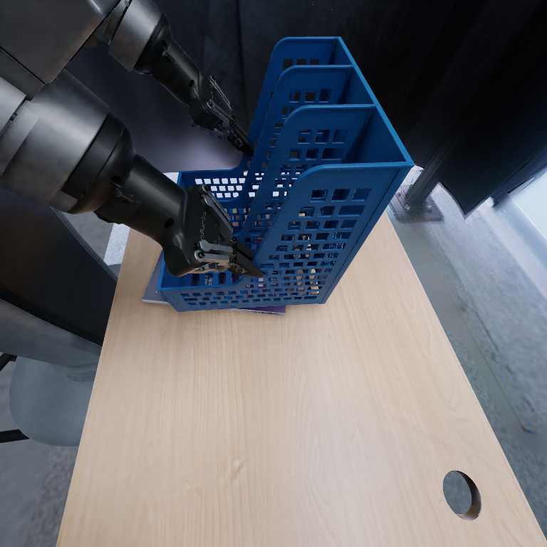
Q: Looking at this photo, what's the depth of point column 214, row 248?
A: around 0.199m
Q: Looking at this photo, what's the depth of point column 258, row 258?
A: around 0.259m
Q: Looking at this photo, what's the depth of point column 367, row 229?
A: around 0.225m
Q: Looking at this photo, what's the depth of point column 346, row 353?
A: around 0.386m
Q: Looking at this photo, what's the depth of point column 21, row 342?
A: around 0.373m
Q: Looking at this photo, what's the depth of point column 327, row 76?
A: around 0.249m
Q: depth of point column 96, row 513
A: around 0.281m
